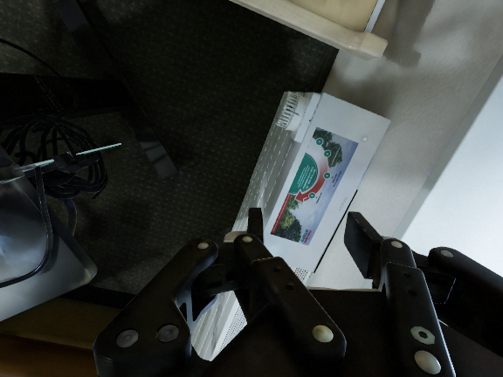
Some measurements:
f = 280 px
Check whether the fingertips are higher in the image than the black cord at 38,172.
No.
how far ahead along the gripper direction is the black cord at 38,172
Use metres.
Something like 0.158 metres.
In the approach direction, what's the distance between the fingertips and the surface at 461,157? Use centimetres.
Approx. 12.5 centimetres.
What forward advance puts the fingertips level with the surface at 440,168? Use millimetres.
About 131 millimetres.
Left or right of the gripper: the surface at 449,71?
Right for the surface at 449,71.
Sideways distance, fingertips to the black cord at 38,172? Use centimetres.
Roughly 28.2 centimetres to the left.
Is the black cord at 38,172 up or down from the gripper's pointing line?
It's down in the gripper's frame.
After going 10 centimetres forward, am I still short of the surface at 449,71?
Yes
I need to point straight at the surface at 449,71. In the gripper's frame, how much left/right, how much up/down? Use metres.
It's 0.211 metres to the right and 0.100 metres up.
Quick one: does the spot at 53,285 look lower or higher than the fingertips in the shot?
The spot at 53,285 is lower in the shot.
